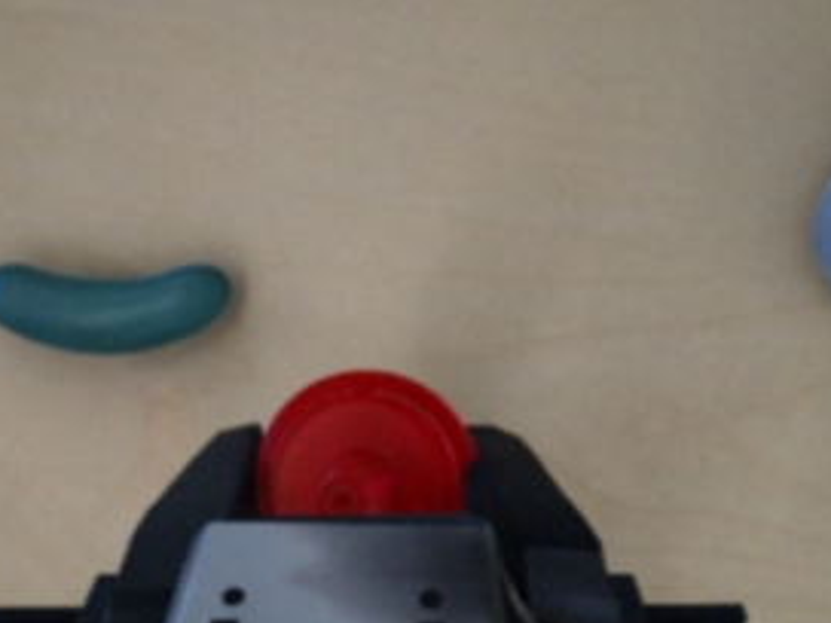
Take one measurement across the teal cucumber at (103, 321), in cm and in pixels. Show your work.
Physical size ~ 2.2 cm
Endpoints: (103, 277), (103, 356)
Size in the image = 356 - 277 = 79 px
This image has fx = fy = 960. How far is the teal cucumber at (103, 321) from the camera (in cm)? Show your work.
Depth = focal length * physical size / size in the image = 960 * 2.2 / 79 = 26.7 cm
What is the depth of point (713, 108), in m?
0.283
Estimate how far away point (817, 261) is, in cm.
28.6
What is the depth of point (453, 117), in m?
0.284
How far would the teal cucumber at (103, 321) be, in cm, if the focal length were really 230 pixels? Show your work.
Depth = focal length * physical size / size in the image = 230 * 2.2 / 79 = 6.4 cm
